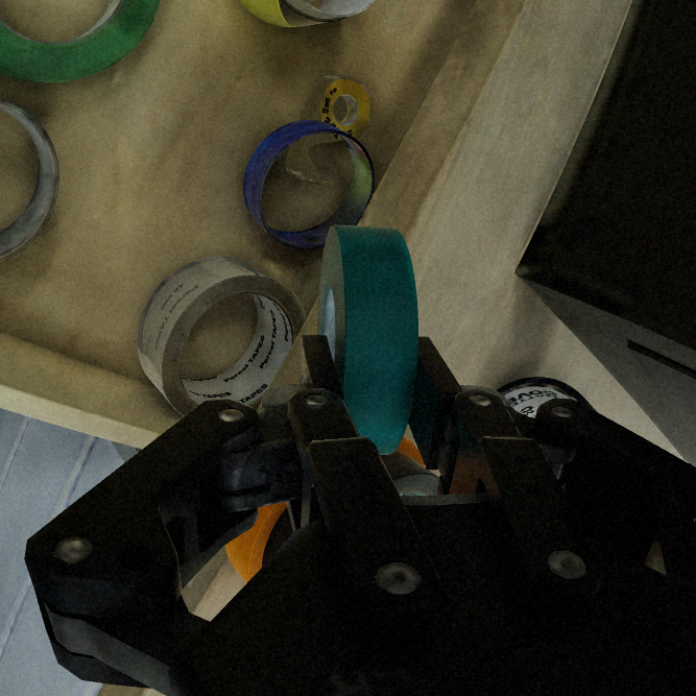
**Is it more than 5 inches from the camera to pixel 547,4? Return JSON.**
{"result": true}

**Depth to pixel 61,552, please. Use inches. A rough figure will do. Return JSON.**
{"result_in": 3}

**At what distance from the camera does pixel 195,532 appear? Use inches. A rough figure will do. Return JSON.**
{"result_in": 4}

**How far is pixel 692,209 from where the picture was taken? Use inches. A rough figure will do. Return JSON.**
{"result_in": 10}

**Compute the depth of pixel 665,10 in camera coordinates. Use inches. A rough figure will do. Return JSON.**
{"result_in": 12}

